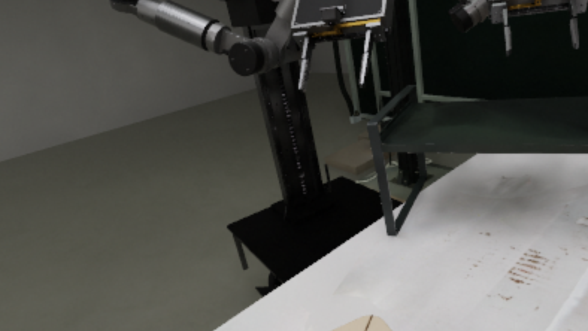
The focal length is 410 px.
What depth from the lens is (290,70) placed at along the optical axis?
132.3 centimetres

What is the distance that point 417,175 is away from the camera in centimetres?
210.5

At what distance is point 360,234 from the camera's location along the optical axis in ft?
2.062

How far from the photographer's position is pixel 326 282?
1.777ft

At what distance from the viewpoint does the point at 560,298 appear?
413mm

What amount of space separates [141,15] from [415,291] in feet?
2.530

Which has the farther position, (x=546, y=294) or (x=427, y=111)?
(x=427, y=111)

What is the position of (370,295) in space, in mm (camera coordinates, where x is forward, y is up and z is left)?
(496, -161, -96)

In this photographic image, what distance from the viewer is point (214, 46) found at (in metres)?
0.846

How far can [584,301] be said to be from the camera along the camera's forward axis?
40.1 centimetres

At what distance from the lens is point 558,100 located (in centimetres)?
57.1

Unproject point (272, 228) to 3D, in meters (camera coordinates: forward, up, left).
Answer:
(1.398, -0.211, 0.063)

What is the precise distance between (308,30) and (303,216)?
0.821 meters

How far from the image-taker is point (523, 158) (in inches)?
29.32

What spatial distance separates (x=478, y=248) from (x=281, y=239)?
2.794ft

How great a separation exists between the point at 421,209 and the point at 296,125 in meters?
0.778

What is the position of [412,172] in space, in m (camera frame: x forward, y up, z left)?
(2.109, -0.036, -0.637)

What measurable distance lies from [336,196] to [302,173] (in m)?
0.197

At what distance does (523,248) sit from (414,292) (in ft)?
0.546
